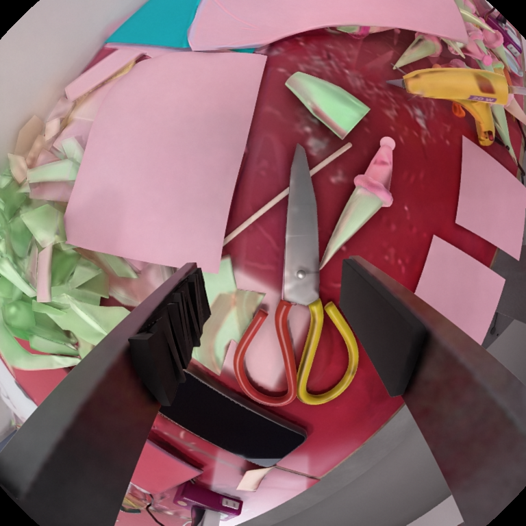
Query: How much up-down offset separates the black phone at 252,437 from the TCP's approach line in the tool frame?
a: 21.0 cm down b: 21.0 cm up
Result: a: 21.0 cm down
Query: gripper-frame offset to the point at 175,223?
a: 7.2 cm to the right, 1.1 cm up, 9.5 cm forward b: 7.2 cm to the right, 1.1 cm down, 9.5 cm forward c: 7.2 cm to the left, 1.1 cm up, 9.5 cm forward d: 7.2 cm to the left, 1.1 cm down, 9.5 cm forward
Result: c: 7.2 cm to the left, 1.1 cm up, 9.5 cm forward
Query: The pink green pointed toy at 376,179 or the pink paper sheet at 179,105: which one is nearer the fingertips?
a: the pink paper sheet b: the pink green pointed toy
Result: b: the pink green pointed toy
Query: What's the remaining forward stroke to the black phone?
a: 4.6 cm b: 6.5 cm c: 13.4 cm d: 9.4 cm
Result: b: 6.5 cm
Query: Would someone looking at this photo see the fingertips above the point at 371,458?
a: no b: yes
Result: b: yes
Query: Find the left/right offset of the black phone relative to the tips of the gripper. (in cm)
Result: 1.6 cm to the left
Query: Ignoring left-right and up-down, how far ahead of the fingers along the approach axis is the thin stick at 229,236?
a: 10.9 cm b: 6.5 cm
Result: a: 10.9 cm
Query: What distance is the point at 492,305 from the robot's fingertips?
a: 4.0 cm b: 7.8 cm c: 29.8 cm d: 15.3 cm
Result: c: 29.8 cm
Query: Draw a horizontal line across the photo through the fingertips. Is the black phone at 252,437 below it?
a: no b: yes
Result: b: yes
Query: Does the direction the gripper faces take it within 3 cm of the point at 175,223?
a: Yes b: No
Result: b: No
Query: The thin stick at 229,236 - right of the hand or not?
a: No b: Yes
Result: a: No
